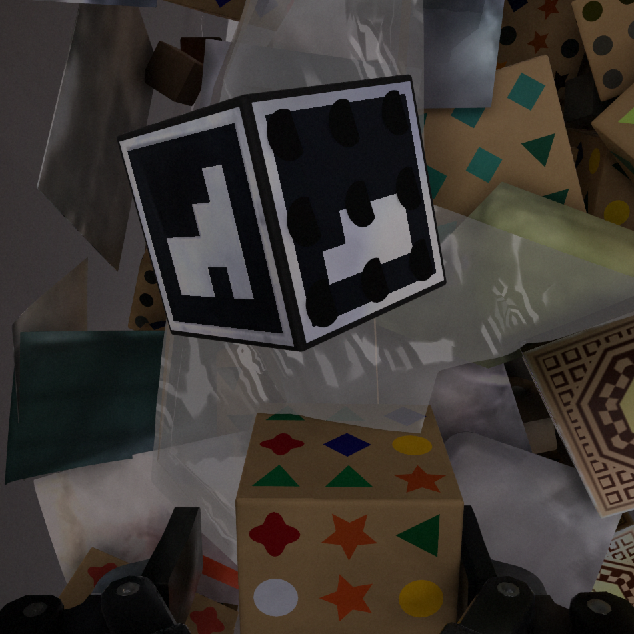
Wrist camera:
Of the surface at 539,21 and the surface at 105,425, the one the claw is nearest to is the surface at 105,425.
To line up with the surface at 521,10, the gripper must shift right.
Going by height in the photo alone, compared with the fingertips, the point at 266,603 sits lower.
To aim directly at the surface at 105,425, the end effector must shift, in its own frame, up.
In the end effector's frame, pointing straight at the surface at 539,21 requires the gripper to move up.
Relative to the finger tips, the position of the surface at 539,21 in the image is higher.
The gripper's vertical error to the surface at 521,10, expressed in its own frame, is 6.8 inches up.
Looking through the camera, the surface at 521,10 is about 10.8 inches away.
